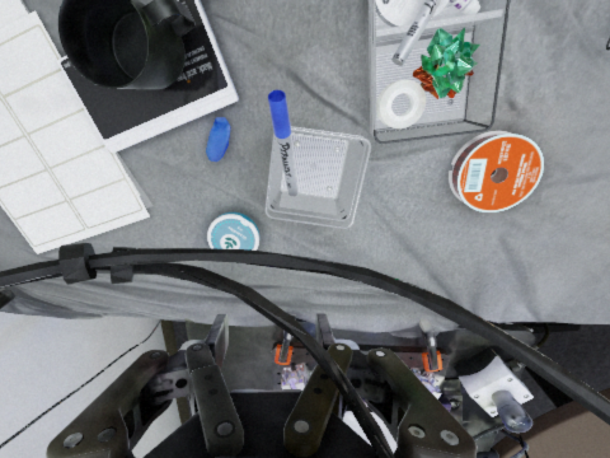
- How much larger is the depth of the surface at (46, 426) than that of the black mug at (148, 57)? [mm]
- 450 mm
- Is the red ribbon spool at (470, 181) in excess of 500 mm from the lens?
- nope
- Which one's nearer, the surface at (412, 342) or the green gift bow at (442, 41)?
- the green gift bow at (442, 41)
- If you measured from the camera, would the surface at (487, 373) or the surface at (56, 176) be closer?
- the surface at (56, 176)
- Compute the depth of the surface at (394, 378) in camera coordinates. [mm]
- 133 mm
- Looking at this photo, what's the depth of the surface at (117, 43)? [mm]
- 319 mm
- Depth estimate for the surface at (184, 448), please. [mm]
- 97 mm
